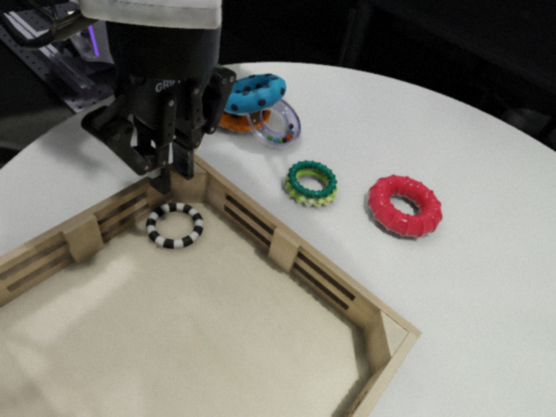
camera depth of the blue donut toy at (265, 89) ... 0.512 m
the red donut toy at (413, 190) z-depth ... 0.512 m
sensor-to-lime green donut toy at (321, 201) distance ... 0.485 m
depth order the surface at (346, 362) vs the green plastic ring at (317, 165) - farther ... the green plastic ring at (317, 165)
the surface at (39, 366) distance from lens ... 0.325 m
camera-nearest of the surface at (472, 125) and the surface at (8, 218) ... the surface at (8, 218)
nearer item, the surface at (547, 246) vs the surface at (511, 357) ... the surface at (511, 357)
